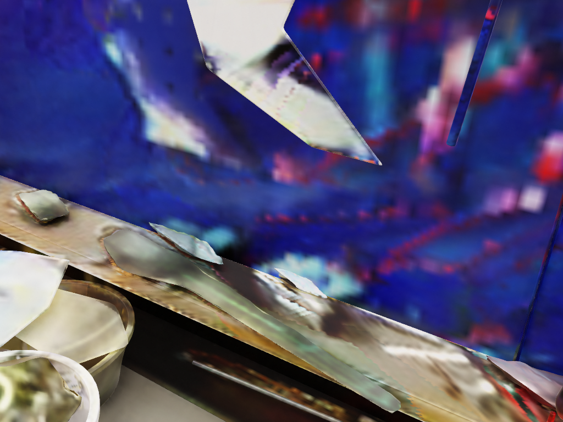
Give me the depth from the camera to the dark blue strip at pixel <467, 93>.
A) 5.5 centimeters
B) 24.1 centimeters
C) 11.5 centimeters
B) 24.1 centimeters
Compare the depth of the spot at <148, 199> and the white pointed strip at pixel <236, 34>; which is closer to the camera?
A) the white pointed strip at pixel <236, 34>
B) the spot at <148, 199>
A) the white pointed strip at pixel <236, 34>
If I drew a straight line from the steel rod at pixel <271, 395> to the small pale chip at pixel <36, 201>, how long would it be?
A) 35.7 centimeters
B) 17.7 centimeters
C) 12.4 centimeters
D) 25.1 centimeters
D) 25.1 centimeters
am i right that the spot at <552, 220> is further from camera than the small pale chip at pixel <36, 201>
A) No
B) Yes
A) No
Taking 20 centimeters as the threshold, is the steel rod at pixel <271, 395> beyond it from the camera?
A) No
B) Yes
B) Yes
